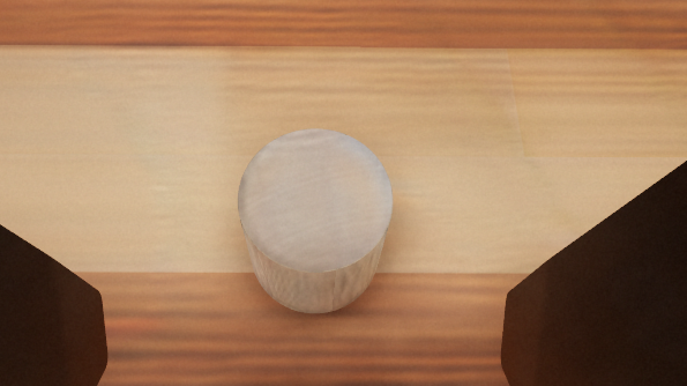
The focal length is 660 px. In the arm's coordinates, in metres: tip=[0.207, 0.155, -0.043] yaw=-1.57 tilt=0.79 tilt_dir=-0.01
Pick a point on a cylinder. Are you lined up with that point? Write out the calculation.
Cylinder: pixel (296, 191)
Spot straight below the gripper: (306, 373)
Offset right in the image ≈ -0.002 m
Offset up in the image ≈ 0.027 m
Image right, in the arm's axes = (cos(yaw), sin(yaw)) = (cos(-1.57), sin(-1.57)) = (0.001, -1.000)
Image up, in the arm's axes = (-sin(yaw), cos(yaw)) = (1.000, 0.001)
Move = offset right × image right + offset up × image up = -0.002 × (0.001, -1.000) + 0.027 × (1.000, 0.001) = (0.027, 0.002) m
Goal = tip + move = (0.207, 0.155) + (0.027, 0.002) = (0.234, 0.157) m
Distance to move = √(0.027² + 0.002²) = 0.027 m
Lined up (within 0.02 m)? 0.027 ≥ 0.02, so no
